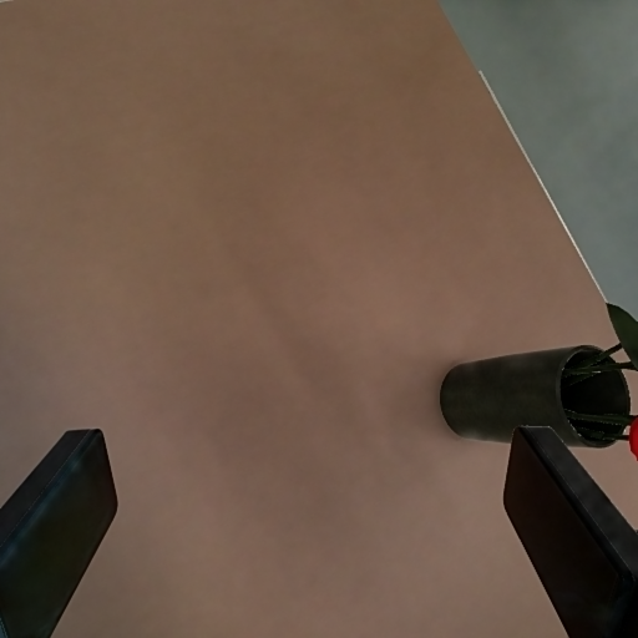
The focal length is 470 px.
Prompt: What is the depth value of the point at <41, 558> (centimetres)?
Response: about 7.6 cm

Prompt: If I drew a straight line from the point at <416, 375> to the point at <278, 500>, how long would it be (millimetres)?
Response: about 208 mm

